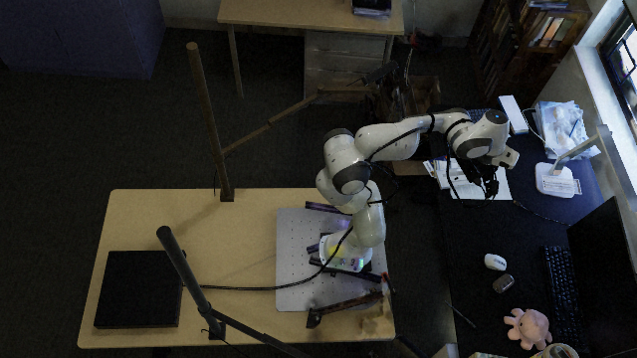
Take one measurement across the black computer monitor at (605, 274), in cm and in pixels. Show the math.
True span ≈ 53.5 cm
Endpoints: (593, 209), (620, 352)
Apparent span = √((620 − 593)² + (352 − 209)²) = 146 px
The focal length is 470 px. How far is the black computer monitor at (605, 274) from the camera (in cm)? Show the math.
Depth = focal length × true span ÷ apparent span = 470 × 53.5 ÷ 146 = 172.2 cm
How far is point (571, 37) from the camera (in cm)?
274.7
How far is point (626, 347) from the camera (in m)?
1.582
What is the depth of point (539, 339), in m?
1.792
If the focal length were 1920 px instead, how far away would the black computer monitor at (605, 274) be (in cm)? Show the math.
Depth = focal length × true span ÷ apparent span = 1920 × 53.5 ÷ 146 = 703.6 cm
